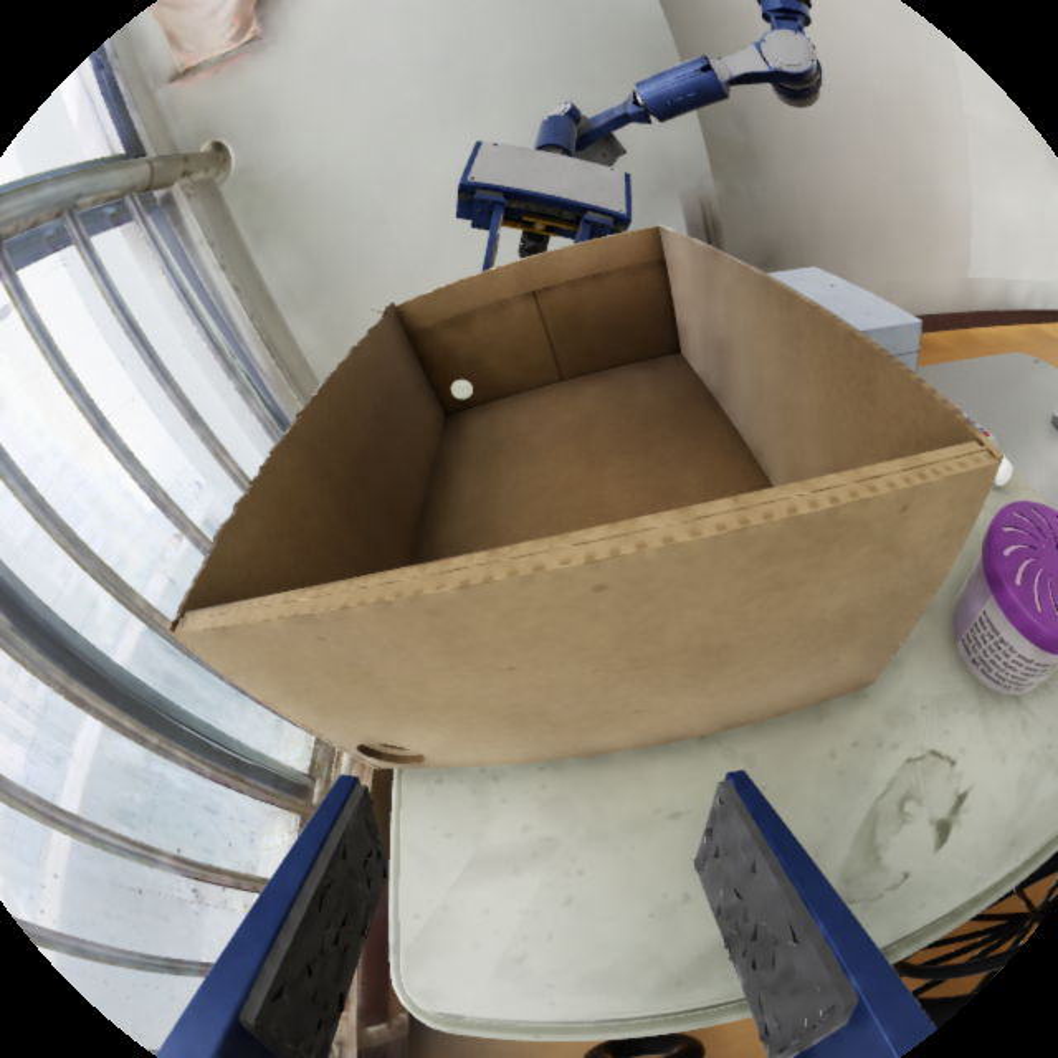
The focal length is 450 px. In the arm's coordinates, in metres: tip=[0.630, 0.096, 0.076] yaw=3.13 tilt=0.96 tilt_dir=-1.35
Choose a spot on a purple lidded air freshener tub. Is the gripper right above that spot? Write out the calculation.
Purple lidded air freshener tub: pixel (997, 658)
Spot straight below the gripper: (604, 855)
Error right in the image ≈ 0.149 m
Error up in the image ≈ 0.023 m
Image right, in the arm's axes = (cos(yaw), sin(yaw)) = (cos(3.13), sin(3.13)) = (-1.000, 0.012)
Image up, in the arm's axes = (-sin(yaw), cos(yaw)) = (-0.012, -1.000)
Move = error right · image right + error up · image up = 0.149 · (-1.000, 0.012) + 0.023 · (-0.012, -1.000) = (-0.149, -0.021) m
New position = tip + move = (0.630, 0.096) + (-0.149, -0.021) = (0.481, 0.075) m
Length of the move = √((-0.149)² + (-0.021)²) = 0.150 m
Lined up (within 0.02 m)? 0.150 ≥ 0.02, so no
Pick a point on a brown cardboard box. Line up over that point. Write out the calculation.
Brown cardboard box: pixel (627, 435)
Spot straight below the gripper: (604, 855)
Error right in the image ≈ 0.037 m
Error up in the image ≈ 0.214 m
Image right, in the arm's axes = (cos(yaw), sin(yaw)) = (cos(3.13), sin(3.13)) = (-1.000, 0.012)
Image up, in the arm's axes = (-sin(yaw), cos(yaw)) = (-0.012, -1.000)
Move = error right · image right + error up · image up = 0.037 · (-1.000, 0.012) + 0.214 · (-0.012, -1.000) = (-0.040, -0.214) m
New position = tip + move = (0.630, 0.096) + (-0.040, -0.214) = (0.590, -0.118) m
Length of the move = √((-0.040)² + (-0.214)²) = 0.218 m
Lined up to begin with (within 0.02 m)? 0.218 ≥ 0.02, so no
